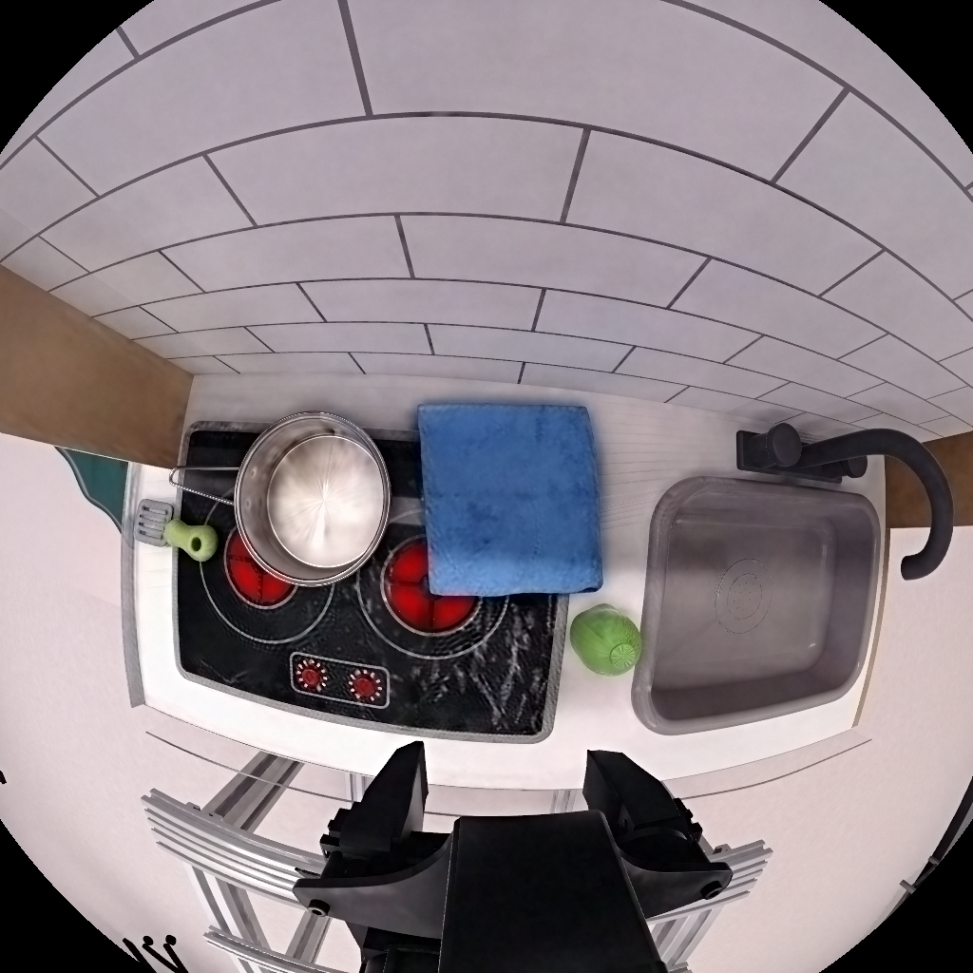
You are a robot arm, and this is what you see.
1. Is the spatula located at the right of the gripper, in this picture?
nope
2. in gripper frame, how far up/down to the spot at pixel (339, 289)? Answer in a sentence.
The gripper's vertical error to the spot at pixel (339, 289), expressed in its own frame, is 17.8 centimeters up.
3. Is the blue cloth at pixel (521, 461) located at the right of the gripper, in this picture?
yep
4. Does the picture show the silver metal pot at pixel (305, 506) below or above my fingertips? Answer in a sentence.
The silver metal pot at pixel (305, 506) appears above the fingertips in the picture.
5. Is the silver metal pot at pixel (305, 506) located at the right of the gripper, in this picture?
nope
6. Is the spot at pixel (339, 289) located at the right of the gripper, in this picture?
nope
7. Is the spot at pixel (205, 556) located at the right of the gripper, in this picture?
nope
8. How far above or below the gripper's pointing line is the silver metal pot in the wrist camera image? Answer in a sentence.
To line the gripper up with the silver metal pot in its own frame, it must move 9.1 centimeters up.
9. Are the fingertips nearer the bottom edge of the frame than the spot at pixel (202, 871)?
Nope.
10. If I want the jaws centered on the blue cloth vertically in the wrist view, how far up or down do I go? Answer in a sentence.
The gripper's vertical error to the blue cloth, expressed in its own frame, is 11.8 centimeters up.
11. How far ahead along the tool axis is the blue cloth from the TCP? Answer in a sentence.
Along the tool axis, the blue cloth sits beyond the tool tip by 11.0 centimeters.
